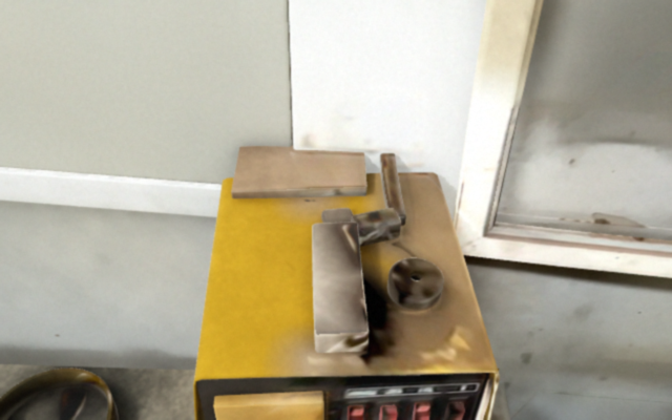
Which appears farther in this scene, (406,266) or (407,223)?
(407,223)

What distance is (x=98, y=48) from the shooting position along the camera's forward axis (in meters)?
0.517

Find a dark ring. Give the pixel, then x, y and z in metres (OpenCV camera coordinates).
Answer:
(91, 382), at (-0.268, 0.189, 0.676)

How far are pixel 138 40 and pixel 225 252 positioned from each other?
7.60 inches

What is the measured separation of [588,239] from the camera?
532 mm

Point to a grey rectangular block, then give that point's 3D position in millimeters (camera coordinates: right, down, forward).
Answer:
[341,306], at (4, 63, 406)

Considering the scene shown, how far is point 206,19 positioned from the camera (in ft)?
1.610

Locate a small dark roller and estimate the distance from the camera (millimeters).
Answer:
[404,278], 431 millimeters

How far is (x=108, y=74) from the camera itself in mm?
532

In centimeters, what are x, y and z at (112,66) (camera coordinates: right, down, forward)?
(-19.1, -12.2, 52.7)

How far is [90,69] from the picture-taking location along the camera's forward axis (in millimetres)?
531

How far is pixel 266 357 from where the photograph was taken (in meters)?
0.399

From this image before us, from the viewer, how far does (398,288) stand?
425 millimetres

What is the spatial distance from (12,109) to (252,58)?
0.238 metres

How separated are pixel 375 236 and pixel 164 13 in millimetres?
244

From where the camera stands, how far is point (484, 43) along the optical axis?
43.1 cm

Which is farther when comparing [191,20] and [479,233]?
[479,233]

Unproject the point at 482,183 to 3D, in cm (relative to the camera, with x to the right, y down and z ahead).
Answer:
(12.0, -2.2, 50.5)

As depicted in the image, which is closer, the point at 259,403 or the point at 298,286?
the point at 259,403

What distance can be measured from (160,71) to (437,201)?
0.260 meters
